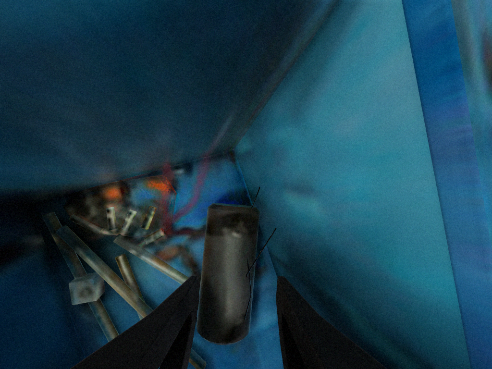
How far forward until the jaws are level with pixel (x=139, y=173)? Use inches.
1.4 inches
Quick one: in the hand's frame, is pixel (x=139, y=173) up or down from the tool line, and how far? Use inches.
1.7 inches up
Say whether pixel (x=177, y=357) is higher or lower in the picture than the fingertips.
lower
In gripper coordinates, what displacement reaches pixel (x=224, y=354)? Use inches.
0.4 inches to the left, 2.3 inches down and 0.4 inches forward
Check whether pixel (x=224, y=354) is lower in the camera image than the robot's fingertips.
yes
